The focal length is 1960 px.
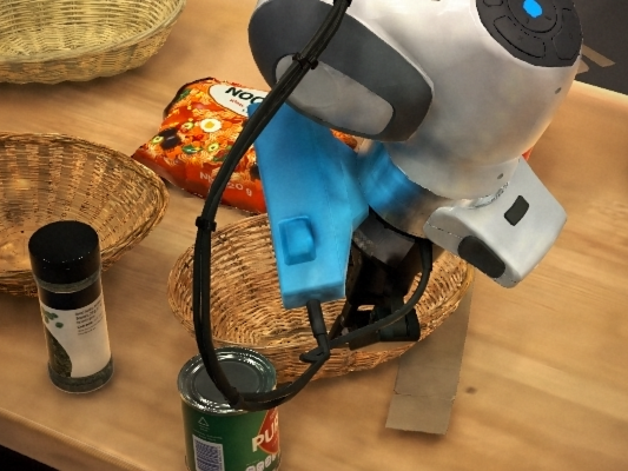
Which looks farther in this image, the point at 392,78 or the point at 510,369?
the point at 510,369

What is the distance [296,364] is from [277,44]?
1.235 feet

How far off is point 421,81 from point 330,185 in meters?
0.125

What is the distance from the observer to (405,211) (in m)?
1.157

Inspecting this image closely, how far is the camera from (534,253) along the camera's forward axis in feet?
3.824

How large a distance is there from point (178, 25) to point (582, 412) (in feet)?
2.073

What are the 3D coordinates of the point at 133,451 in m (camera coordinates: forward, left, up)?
(1.380, 0.127, -0.153)

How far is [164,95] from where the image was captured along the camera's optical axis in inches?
68.53

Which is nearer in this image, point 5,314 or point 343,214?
point 343,214

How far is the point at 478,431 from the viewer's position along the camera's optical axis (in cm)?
138.5

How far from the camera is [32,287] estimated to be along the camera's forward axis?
58.27 inches

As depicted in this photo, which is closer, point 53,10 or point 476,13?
point 476,13

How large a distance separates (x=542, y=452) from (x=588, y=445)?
0.109 ft

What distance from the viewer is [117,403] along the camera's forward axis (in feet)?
4.661

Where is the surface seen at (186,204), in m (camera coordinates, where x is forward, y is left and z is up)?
(1.611, 0.105, 0.026)

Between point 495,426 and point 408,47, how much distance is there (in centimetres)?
41.0

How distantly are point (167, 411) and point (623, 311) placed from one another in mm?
355

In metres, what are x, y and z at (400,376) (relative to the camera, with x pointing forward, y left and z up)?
(1.431, -0.063, -0.103)

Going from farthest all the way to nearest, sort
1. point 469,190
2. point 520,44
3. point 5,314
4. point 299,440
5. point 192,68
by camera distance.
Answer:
point 192,68, point 5,314, point 299,440, point 469,190, point 520,44

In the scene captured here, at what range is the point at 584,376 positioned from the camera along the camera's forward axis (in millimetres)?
1427

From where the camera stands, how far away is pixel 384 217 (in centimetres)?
117.0

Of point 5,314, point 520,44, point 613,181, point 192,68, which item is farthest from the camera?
point 192,68

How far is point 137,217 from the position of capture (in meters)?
1.543
